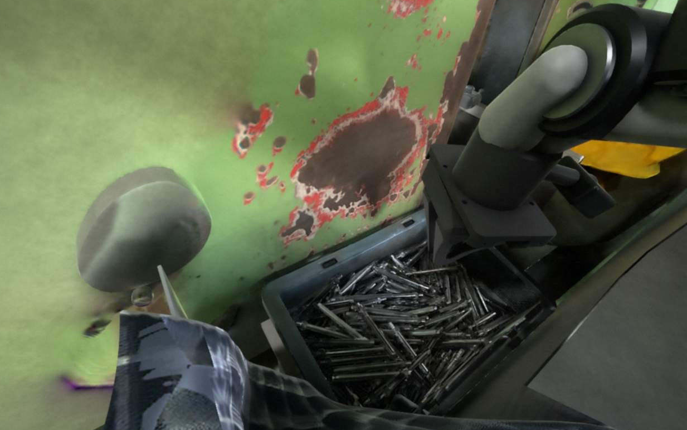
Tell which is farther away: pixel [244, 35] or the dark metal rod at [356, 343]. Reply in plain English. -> Of pixel [244, 35] and the dark metal rod at [356, 343], the one with the larger depth is the dark metal rod at [356, 343].
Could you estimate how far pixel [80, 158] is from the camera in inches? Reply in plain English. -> The camera sees pixel [80, 158] at a depth of 7.1 inches.
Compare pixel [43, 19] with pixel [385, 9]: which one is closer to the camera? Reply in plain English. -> Weighing pixel [43, 19] against pixel [385, 9] for camera distance, the nearer is pixel [43, 19].
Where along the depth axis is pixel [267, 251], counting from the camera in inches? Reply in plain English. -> Pixel [267, 251] is at a depth of 12.8 inches.
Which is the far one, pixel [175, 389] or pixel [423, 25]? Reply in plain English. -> Of the pair pixel [175, 389] and pixel [423, 25], the one farther out is pixel [423, 25].
